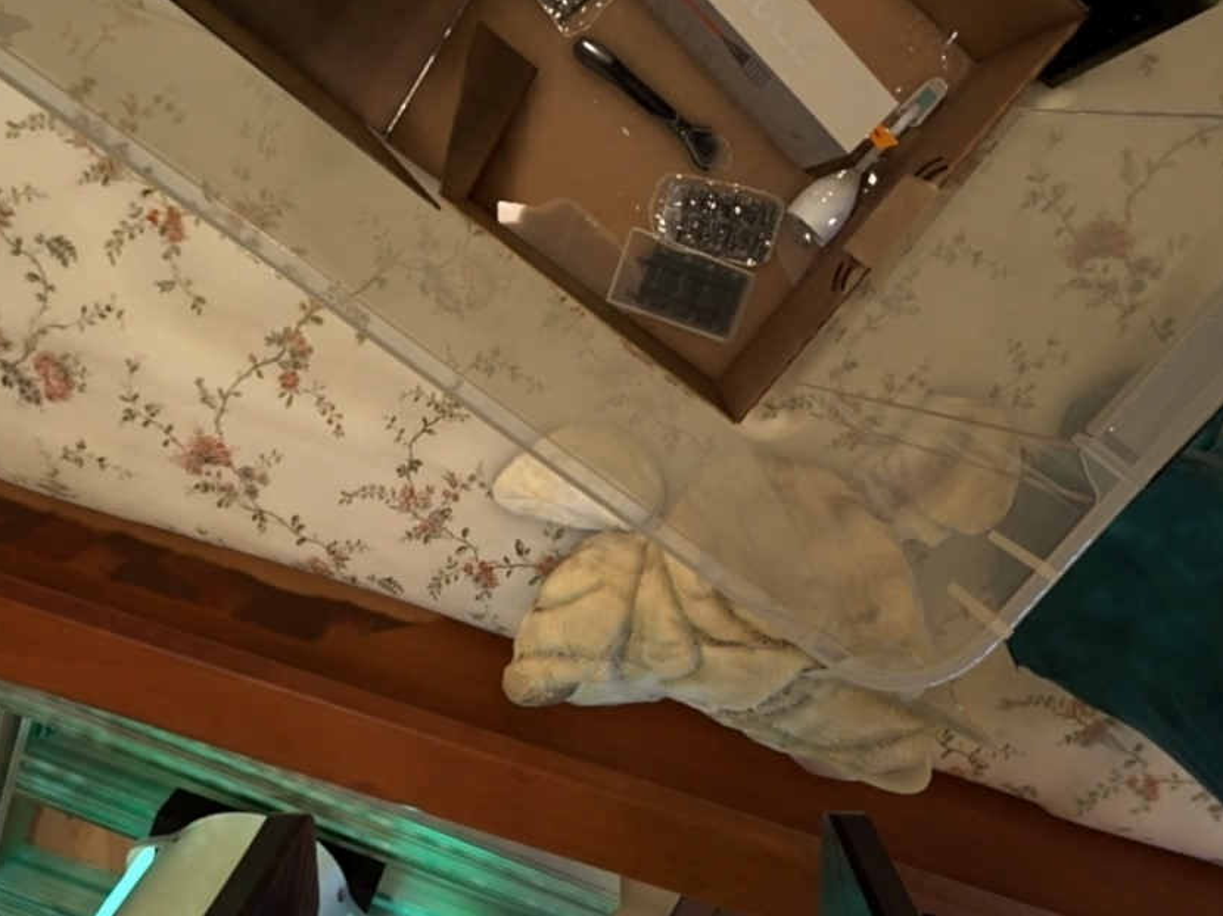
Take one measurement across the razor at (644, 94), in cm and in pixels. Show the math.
Real size ≈ 12.4 cm
Opposite edges: (580, 37), (727, 168)
Size in the image = sqrt((727 - 580)^2 + (168 - 37)^2) = 197 px
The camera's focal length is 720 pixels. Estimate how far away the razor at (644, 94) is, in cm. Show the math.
Depth = focal length * real size / size in the image = 720 * 12.4 / 197 = 45.3 cm
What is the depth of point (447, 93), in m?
0.479
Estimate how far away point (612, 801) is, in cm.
46.7
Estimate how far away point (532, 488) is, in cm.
52.3
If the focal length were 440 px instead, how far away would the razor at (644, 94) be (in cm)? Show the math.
Depth = focal length * real size / size in the image = 440 * 12.4 / 197 = 27.7 cm
